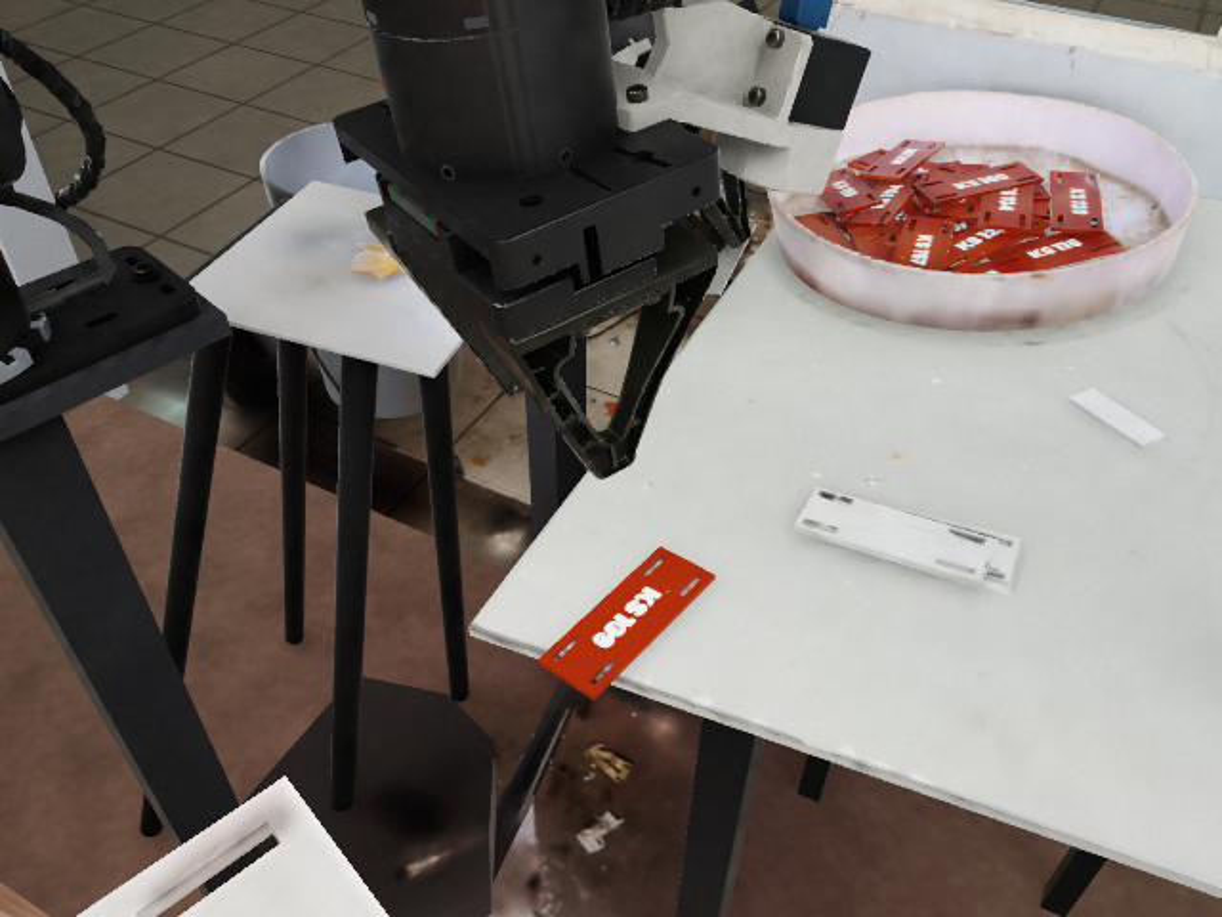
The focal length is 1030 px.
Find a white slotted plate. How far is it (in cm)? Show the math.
Location: (932, 549)
Edges: (803, 510), (988, 563)
Apparent size = √((988 - 803)² + (563 - 510)²) = 192 px
Actual size ≈ 7.5 cm
Depth = focal length · actual size / apparent size = 1030 · 7.5 / 192 = 40.2 cm
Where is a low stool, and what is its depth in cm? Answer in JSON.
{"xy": [344, 677], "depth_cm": 77.7}
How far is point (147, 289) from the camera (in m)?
0.502
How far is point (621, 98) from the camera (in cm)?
26.2
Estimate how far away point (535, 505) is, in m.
1.155
